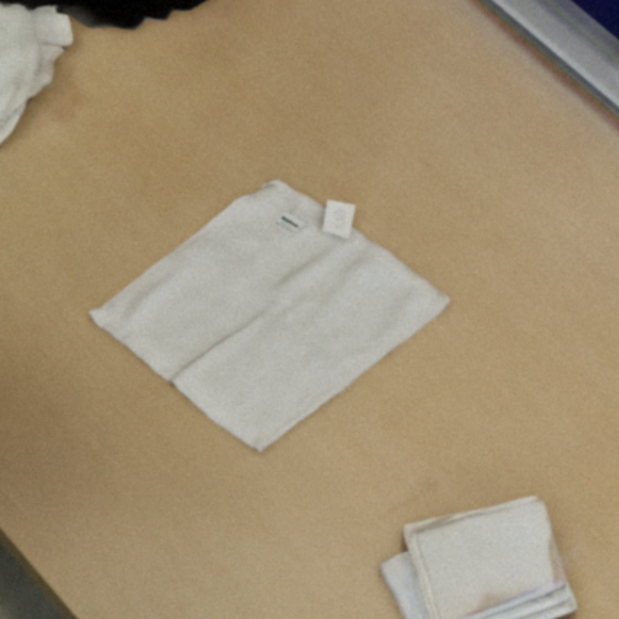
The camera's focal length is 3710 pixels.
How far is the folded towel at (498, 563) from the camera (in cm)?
390.8
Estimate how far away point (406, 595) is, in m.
3.90
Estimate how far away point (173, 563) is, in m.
3.98
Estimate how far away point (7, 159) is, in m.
4.47
